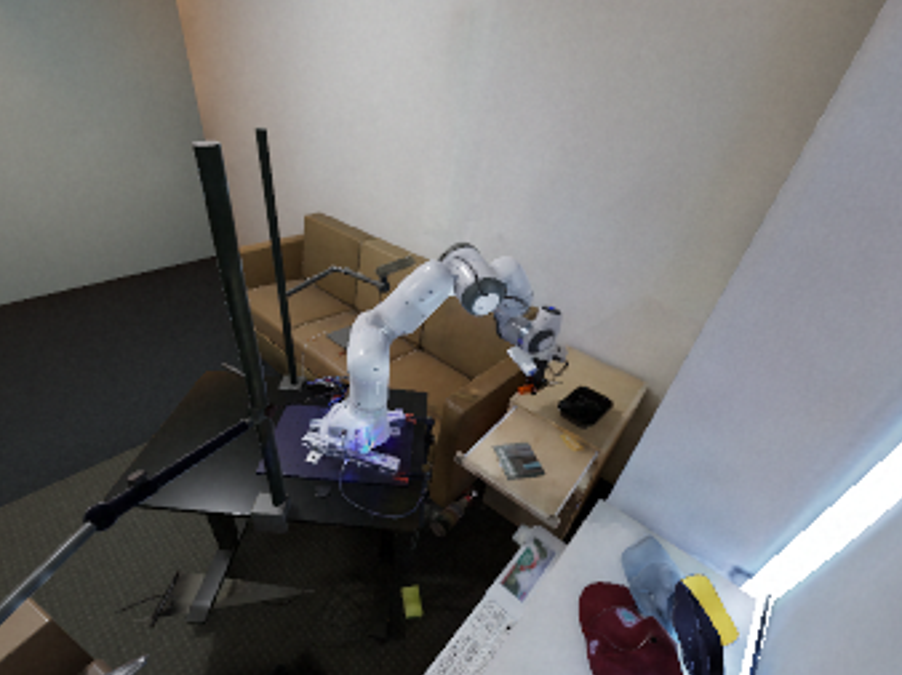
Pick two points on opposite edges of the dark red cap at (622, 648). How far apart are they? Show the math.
Physical size ~ 16.8 cm
Endpoints: (592, 669), (660, 624)
Size in the image = sqrt((660 - 592)**2 + (669 - 624)**2) = 82 px
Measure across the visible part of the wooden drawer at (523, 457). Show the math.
Physical size ~ 34.1 cm
Endpoints: (486, 435), (573, 488)
Size in the image = sqrt((573 - 486)**2 + (488 - 435)**2) = 102 px
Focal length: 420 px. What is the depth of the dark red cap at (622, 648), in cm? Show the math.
Depth = focal length * physical size / size in the image = 420 * 16.8 / 82 = 86.0 cm
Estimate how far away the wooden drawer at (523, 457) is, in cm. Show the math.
Depth = focal length * physical size / size in the image = 420 * 34.1 / 102 = 140.4 cm
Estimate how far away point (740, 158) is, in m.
1.328
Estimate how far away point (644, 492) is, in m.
1.142
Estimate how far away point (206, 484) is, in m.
1.204
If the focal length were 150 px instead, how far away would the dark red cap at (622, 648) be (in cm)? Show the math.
Depth = focal length * physical size / size in the image = 150 * 16.8 / 82 = 30.7 cm
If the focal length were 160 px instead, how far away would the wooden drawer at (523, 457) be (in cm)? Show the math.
Depth = focal length * physical size / size in the image = 160 * 34.1 / 102 = 53.5 cm
